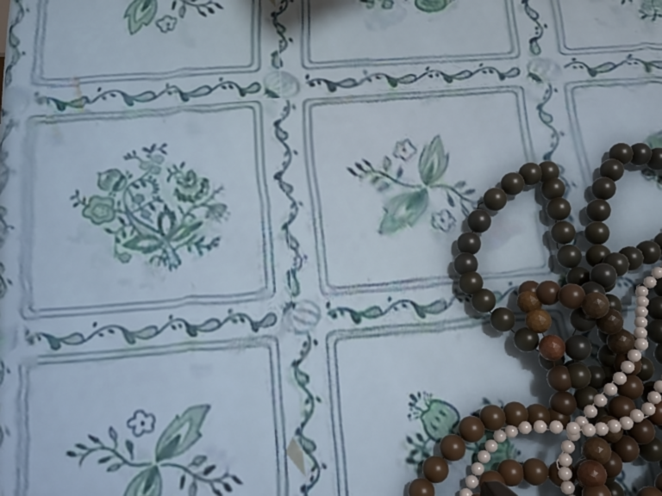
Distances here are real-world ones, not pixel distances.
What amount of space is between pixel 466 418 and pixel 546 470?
28 mm

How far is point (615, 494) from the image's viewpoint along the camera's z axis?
0.672 feet

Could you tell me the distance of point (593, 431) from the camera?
0.20 m

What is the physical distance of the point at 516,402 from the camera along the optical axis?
0.21m

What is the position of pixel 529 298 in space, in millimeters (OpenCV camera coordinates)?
(66, 17, 219)

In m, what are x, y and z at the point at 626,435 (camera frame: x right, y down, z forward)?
(0.094, 0.060, 0.210)

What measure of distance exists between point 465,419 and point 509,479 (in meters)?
0.02

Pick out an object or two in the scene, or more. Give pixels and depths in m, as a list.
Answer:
- dark brown bead necklace (595, 254): 0.224 m
- reddish brown bead necklace (545, 294): 0.216 m
- white pearl necklace (651, 281): 0.224 m

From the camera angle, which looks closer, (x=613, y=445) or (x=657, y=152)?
(x=613, y=445)

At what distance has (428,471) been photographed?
0.20 meters

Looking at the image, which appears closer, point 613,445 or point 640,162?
point 613,445

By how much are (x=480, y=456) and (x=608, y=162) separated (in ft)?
0.38

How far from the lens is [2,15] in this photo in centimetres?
77.2

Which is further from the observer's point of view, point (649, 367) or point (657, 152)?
point (657, 152)

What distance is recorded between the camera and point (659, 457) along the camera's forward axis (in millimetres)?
209

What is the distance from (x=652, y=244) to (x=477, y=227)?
6.0 centimetres

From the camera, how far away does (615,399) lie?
20.9cm

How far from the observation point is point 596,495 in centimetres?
19.5
